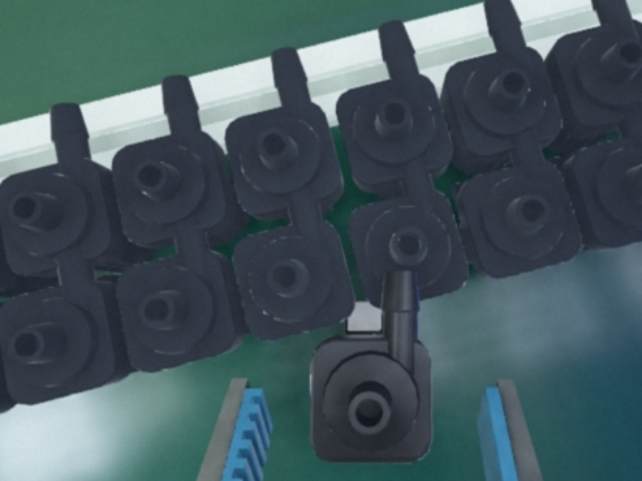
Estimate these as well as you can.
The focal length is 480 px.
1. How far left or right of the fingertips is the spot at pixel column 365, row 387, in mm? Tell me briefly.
It's 3 millimetres left.
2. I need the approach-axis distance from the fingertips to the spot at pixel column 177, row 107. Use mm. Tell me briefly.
Roughly 110 millimetres ahead of the tips.
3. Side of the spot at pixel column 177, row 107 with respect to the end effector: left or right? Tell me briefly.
It's left for the spot at pixel column 177, row 107.
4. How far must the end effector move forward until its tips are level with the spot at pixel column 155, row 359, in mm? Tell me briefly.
43 millimetres from the fingertips.
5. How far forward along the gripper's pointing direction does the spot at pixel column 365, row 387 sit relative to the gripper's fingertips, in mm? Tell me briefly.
Around 20 millimetres forward.
